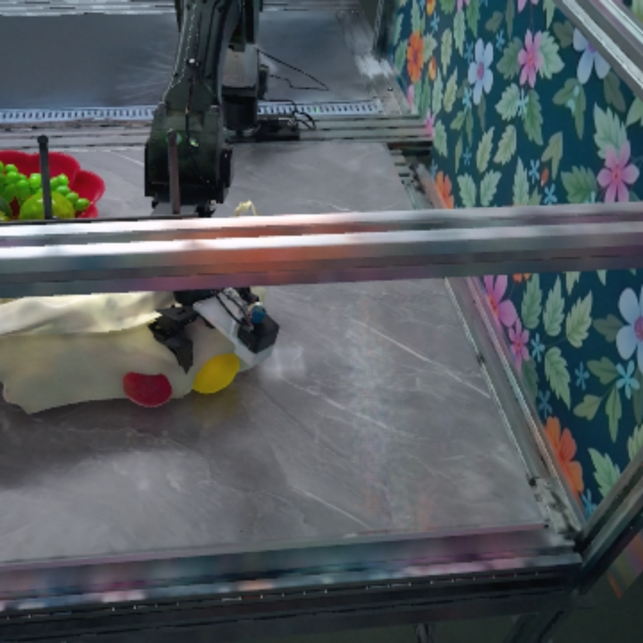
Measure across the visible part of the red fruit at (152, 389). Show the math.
True size ≈ 5.4 cm
Edge pixels: (123, 388), (172, 391)
Size in pixels = √((172 - 123)² + (391 - 388)²) = 49 px
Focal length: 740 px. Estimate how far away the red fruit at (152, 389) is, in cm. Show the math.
Distance = focal length × true size / size in pixels = 740 × 5.4 / 49 = 81.6 cm
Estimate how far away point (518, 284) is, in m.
0.95
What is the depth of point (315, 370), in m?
0.88
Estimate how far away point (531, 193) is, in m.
0.92
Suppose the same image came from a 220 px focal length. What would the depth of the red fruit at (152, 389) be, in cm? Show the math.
Distance = focal length × true size / size in pixels = 220 × 5.4 / 49 = 24.2 cm
